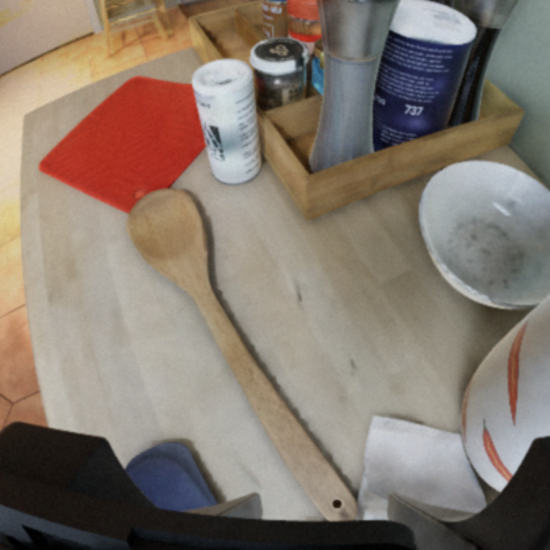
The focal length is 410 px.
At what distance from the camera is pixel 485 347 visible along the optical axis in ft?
0.943

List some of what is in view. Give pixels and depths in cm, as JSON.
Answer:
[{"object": "wooden cooking spoon", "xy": [172, 254], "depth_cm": 33.7}, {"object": "white bowl", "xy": [505, 258], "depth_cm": 31.9}, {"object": "wooden tray", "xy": [447, 146], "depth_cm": 35.1}]

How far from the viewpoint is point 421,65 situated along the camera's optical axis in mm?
276

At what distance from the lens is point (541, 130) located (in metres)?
0.353

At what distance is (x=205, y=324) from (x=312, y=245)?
0.110 m

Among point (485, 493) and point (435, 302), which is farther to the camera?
point (435, 302)

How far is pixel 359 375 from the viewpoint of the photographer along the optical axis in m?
0.286

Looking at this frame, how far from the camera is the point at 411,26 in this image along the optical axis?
26.5cm

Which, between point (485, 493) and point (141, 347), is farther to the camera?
point (141, 347)

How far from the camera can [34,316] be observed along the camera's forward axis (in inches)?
12.92

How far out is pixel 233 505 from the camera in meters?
0.109

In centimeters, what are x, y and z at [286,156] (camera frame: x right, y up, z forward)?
(0.8, 9.8, 33.1)

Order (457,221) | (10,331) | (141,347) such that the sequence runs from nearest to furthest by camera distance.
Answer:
(141,347) → (457,221) → (10,331)

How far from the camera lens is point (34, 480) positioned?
4.1 cm

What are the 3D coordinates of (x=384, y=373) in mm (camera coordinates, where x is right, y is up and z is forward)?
(79, -72, 286)

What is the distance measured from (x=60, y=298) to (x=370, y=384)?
273 millimetres

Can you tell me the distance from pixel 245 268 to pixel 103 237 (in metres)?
0.144

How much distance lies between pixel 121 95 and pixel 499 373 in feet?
1.685
